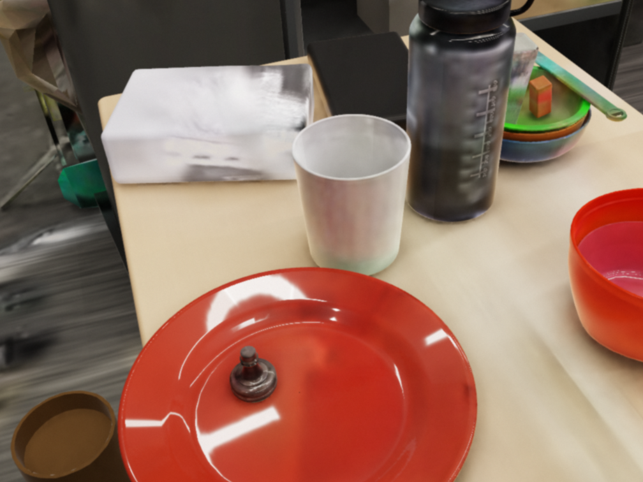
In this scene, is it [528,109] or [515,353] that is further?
[528,109]

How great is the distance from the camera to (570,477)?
0.49 meters

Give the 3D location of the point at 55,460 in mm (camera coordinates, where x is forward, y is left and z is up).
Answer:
(1430, 529, -437)

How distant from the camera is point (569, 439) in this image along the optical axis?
51.2 cm

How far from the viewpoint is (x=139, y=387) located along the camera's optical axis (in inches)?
21.20

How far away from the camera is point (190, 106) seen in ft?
2.51

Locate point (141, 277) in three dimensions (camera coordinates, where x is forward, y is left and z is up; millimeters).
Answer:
(665, 167, -33)

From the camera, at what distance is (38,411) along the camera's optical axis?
1.48 metres

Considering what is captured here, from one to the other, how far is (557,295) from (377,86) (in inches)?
13.88

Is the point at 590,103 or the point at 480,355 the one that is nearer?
the point at 480,355

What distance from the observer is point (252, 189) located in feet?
2.49

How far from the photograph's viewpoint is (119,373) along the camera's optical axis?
183.5 centimetres

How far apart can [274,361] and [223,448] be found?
0.277ft

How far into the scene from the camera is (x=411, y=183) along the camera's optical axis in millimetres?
696

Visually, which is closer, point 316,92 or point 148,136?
point 148,136

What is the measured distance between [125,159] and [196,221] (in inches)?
4.19

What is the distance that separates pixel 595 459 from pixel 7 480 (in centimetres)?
148.7
